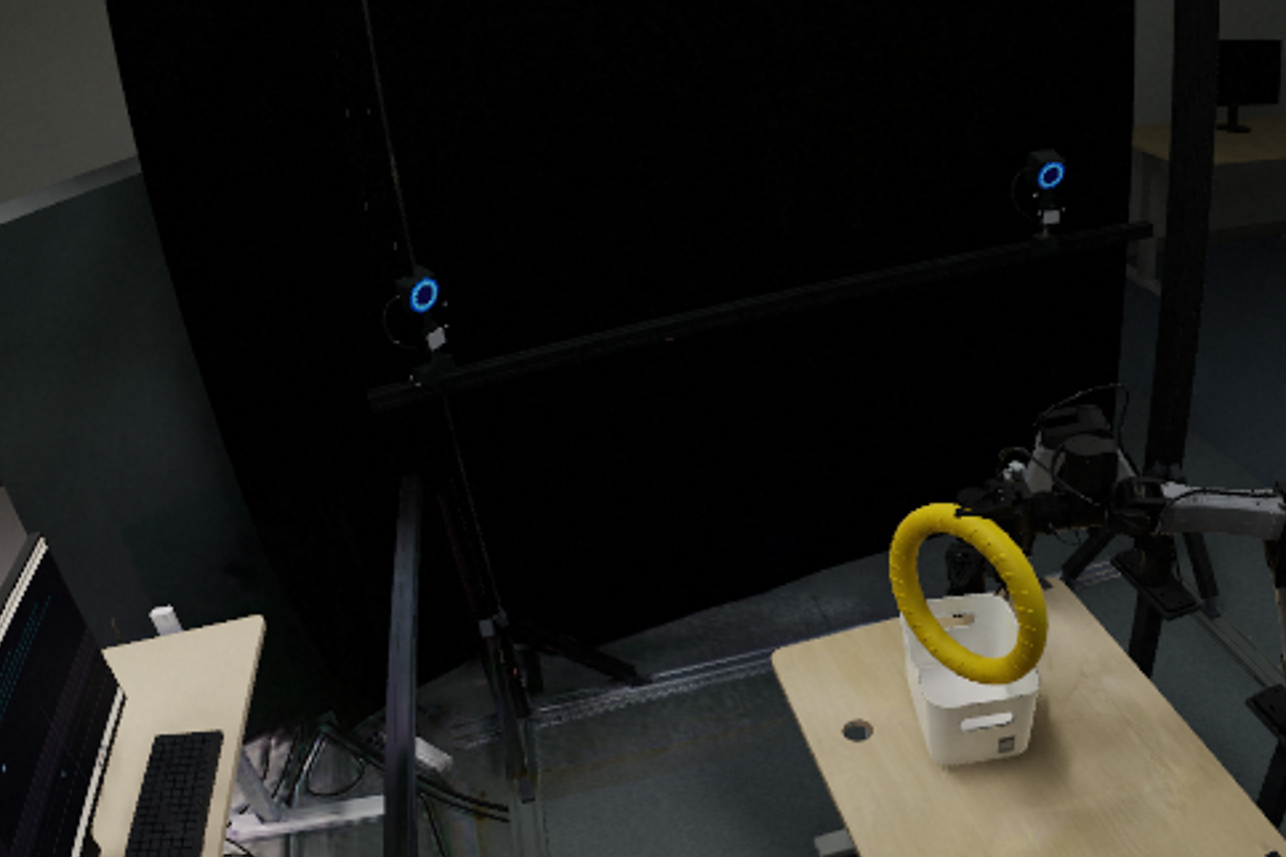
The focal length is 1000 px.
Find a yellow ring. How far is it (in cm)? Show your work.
Location: (922, 626)
Endpoints: (908, 513), (1028, 672)
Apparent size = √((1028 − 908)² + (672 − 513)²) = 199 px
Physical size ≈ 27.9 cm
Distance = focal length × physical size ÷ apparent size = 1000 × 27.9 ÷ 199 = 140.2 cm
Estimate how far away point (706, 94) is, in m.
2.221
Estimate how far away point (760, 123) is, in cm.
234.1
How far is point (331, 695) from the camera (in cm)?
244.3
